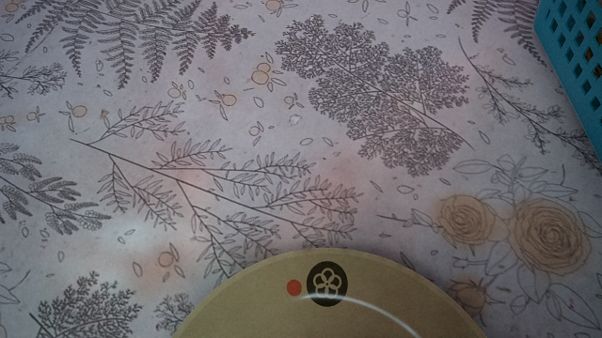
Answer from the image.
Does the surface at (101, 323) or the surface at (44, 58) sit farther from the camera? The surface at (44, 58)
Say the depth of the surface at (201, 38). Approximately 0.248 m
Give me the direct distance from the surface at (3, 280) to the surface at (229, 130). Approximately 0.134 m
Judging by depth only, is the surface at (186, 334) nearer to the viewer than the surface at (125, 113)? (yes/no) Yes
